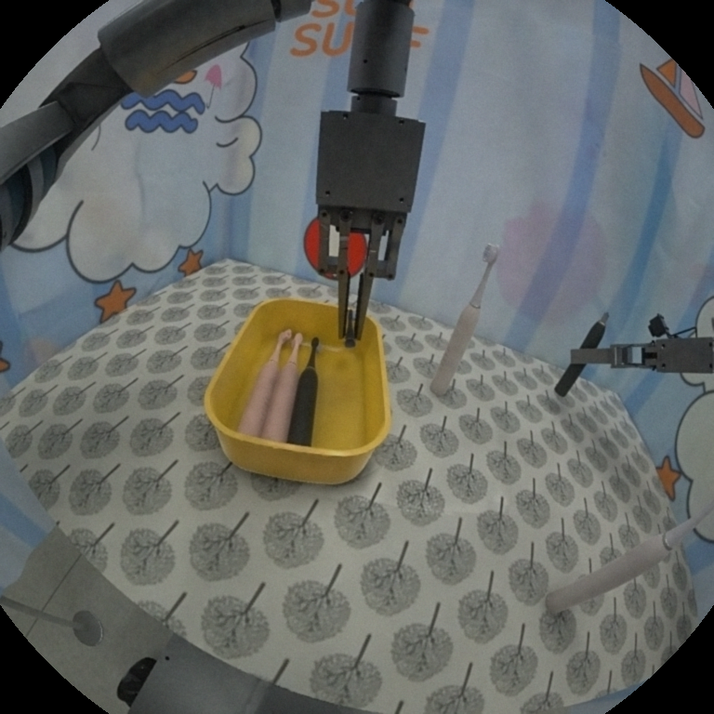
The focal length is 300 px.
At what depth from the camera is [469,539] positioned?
231 millimetres

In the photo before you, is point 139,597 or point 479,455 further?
point 479,455

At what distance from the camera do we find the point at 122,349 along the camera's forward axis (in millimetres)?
333

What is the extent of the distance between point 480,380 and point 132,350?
0.523 m

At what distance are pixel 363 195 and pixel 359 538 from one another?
28.5 centimetres

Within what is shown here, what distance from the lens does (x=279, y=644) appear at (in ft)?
0.444

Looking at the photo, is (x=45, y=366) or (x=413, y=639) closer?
(x=413, y=639)

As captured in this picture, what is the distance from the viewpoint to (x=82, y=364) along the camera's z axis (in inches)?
11.33

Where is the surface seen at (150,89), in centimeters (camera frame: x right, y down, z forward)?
(-12.6, -16.3, 9.8)

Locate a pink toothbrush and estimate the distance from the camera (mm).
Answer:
(250, 426), 260 mm

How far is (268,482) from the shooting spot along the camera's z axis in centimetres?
24.7

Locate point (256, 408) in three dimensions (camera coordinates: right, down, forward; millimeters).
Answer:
(-99, 50, 279)

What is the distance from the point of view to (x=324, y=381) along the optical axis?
1.217ft

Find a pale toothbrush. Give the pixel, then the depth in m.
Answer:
(616,570), 0.121 m

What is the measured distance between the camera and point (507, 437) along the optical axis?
0.353 metres

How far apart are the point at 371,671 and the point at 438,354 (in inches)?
17.32

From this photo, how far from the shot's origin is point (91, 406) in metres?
0.247

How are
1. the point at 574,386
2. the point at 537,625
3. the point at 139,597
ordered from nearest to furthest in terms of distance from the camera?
the point at 139,597, the point at 537,625, the point at 574,386

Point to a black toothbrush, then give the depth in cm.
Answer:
[299, 415], 28.6 cm

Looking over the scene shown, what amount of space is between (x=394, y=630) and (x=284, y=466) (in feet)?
0.534
